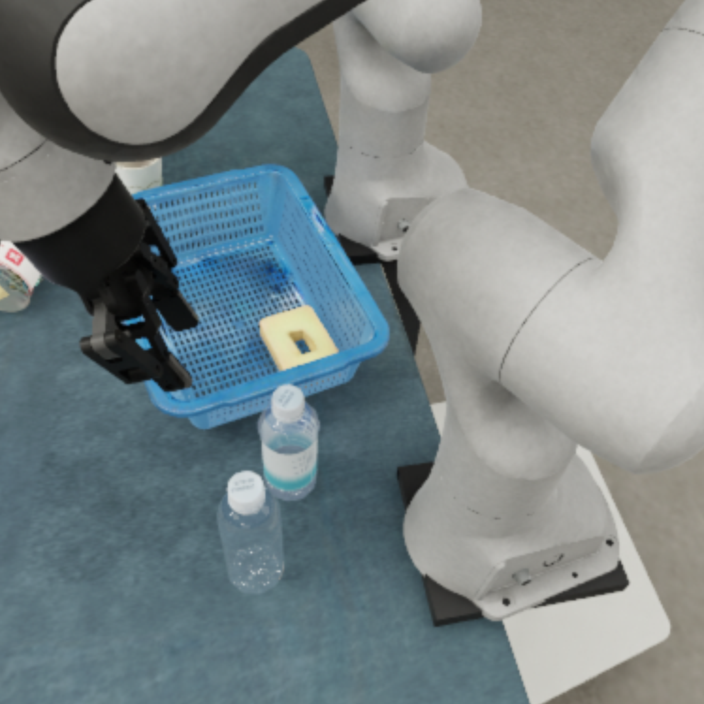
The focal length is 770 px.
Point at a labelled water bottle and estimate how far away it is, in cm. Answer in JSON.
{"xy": [287, 477], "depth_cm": 77.5}
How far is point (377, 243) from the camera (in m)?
1.045
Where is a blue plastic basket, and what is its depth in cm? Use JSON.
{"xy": [272, 179], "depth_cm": 101.1}
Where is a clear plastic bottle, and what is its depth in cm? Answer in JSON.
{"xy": [258, 537], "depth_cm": 65.7}
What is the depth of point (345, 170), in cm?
100.0
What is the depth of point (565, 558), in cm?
76.3
